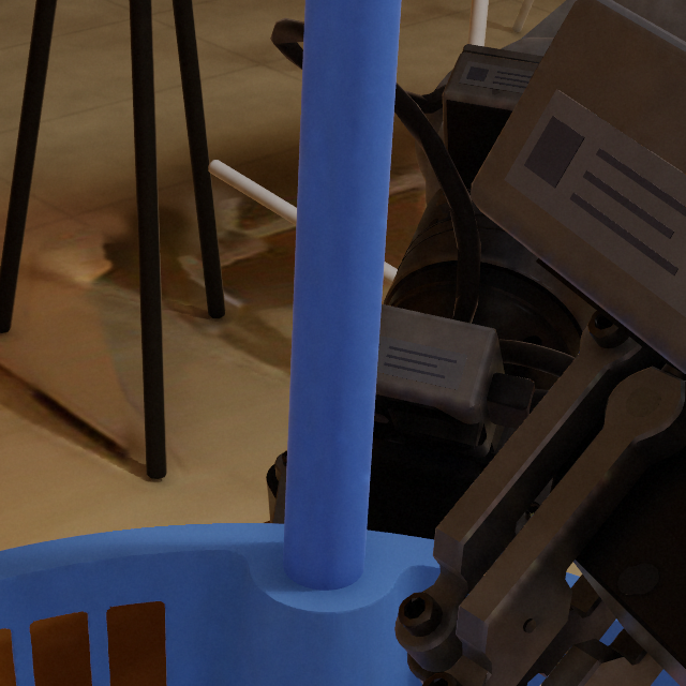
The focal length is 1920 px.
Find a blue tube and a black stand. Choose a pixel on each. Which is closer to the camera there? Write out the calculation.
Blue tube: pixel (358, 175), depth: about 43.4 cm
Black stand: pixel (145, 110), depth: about 153.5 cm
Compare the depths: 43.4 < 153.5
Closer: blue tube
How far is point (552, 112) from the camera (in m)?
0.201
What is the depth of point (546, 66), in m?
0.205
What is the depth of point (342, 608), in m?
0.484
